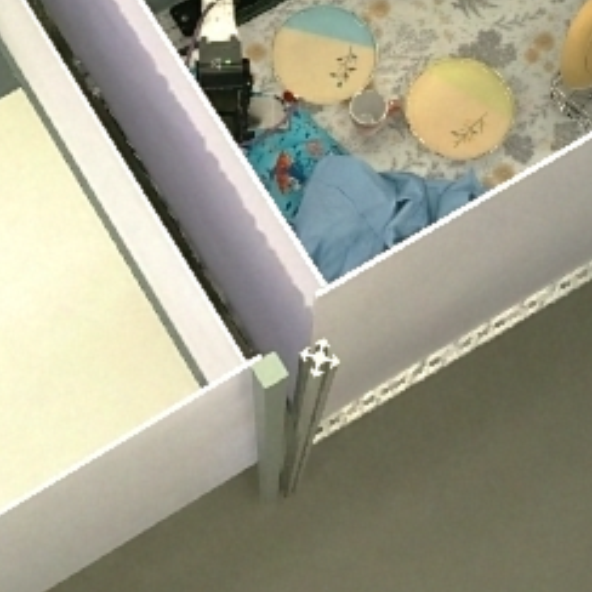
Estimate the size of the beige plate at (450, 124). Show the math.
Actual size ≈ 20.8 cm
Opposite edges: (405, 109), (514, 109)
Apparent size = 514 - 405 = 109 px
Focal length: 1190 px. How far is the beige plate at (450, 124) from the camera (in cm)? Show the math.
Distance from the camera = focal length × actual size / apparent size = 1190 × 20.8 / 109 = 227.1 cm
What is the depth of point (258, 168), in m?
2.165
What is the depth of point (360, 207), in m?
2.139
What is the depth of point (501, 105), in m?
2.268
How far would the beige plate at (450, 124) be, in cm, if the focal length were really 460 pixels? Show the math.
Distance from the camera = focal length × actual size / apparent size = 460 × 20.8 / 109 = 87.8 cm
